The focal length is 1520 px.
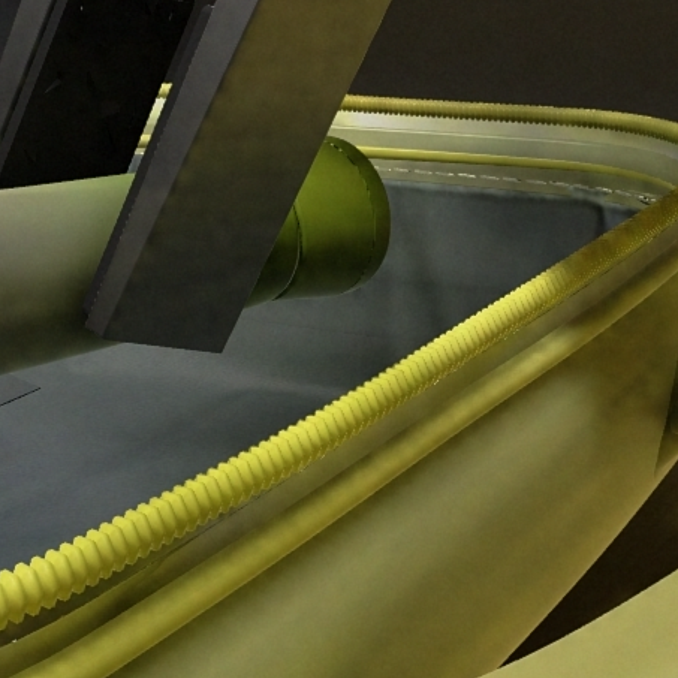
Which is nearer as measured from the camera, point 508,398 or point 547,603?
point 508,398

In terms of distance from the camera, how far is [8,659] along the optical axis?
0.129 m

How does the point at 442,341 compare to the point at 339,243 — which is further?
the point at 339,243

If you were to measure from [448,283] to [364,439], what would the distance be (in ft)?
0.667

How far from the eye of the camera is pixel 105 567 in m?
0.133

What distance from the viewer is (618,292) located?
230 millimetres

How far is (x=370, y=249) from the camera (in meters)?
0.240

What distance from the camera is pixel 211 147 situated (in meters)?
0.192

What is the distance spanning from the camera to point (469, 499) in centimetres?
18.8

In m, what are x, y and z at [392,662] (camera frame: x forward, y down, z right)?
(0.178, 0.037, 0.006)

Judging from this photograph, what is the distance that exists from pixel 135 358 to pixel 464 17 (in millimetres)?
398

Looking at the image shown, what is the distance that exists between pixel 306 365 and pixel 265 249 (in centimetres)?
17.3

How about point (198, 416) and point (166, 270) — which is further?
point (198, 416)

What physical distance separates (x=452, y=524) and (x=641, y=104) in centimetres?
56.2

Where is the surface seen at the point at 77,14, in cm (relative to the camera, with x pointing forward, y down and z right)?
(20.7, -4.5, -3.6)

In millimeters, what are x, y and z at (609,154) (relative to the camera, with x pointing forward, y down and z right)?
(335, -41, 60)

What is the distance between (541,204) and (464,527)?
0.581ft

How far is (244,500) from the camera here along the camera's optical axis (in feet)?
0.488

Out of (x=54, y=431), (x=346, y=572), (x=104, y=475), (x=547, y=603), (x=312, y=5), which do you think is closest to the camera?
(x=346, y=572)

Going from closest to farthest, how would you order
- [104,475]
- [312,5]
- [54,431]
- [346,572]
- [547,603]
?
[346,572], [312,5], [547,603], [104,475], [54,431]

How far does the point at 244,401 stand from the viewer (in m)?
0.367

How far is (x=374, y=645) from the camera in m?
0.172
